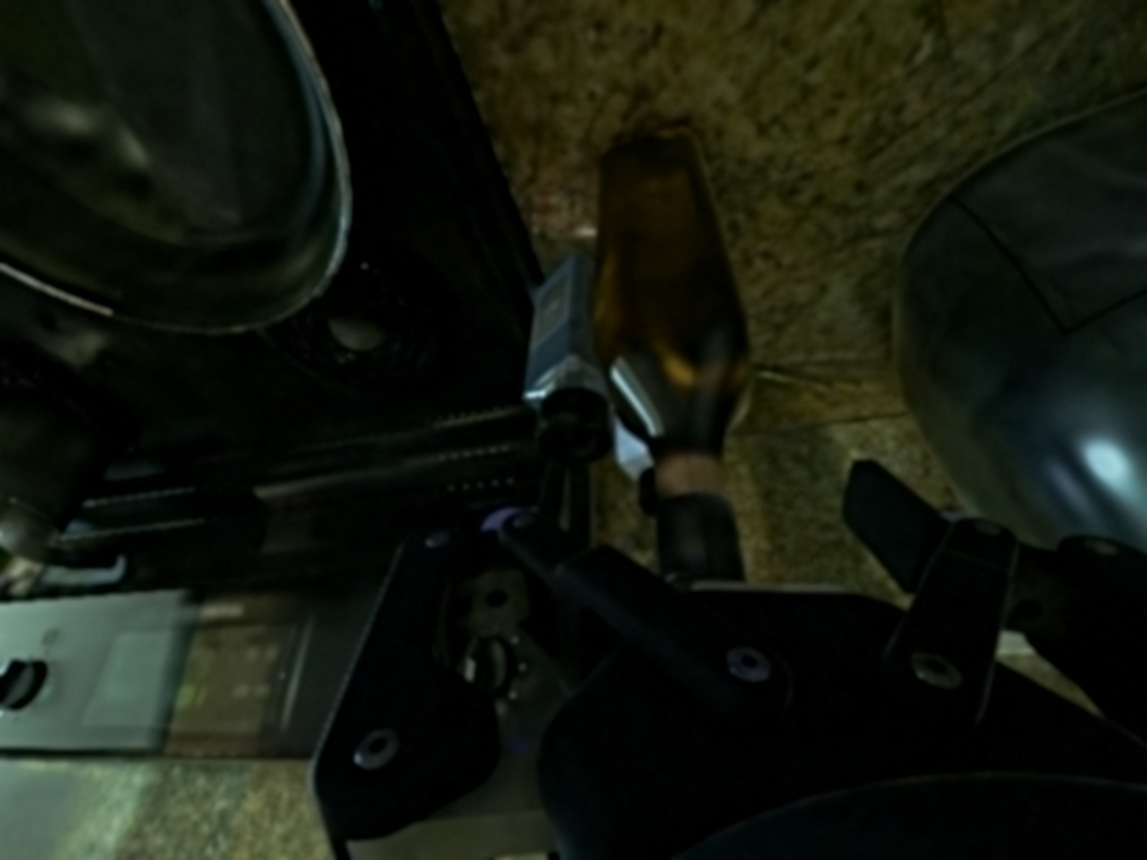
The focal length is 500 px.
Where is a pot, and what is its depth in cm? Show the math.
Position in the image: (43, 448)
Edges: (59, 407), (59, 567)
Span in the image = 567 - 407 = 160 px
Actual span ~ 17.1 cm
Distance from the camera = focal length * actual span / span in the image = 500 * 17.1 / 160 = 53.4 cm
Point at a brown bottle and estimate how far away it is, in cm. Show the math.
Position in the image: (649, 350)
Edges: (593, 342), (743, 300)
Span in the image = sqrt((743 - 593)**2 + (342 - 300)**2) = 156 px
Actual span ~ 6.9 cm
Distance from the camera = focal length * actual span / span in the image = 500 * 6.9 / 156 = 22.1 cm
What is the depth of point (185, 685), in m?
0.47
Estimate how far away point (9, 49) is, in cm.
27.7
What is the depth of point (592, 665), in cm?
9.9
